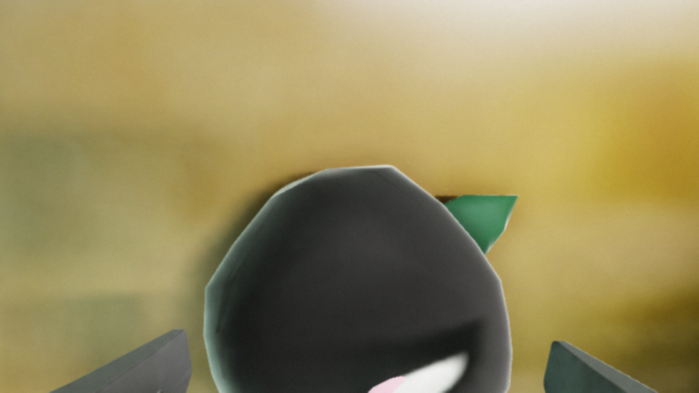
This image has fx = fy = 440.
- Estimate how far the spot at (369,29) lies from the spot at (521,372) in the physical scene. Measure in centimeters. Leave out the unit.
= 14.4
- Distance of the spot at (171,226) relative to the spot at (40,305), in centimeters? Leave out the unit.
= 5.8
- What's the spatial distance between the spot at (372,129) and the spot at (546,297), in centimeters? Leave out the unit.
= 9.2
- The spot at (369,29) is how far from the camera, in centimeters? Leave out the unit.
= 12.9
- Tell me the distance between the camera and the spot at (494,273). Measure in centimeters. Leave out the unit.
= 13.3
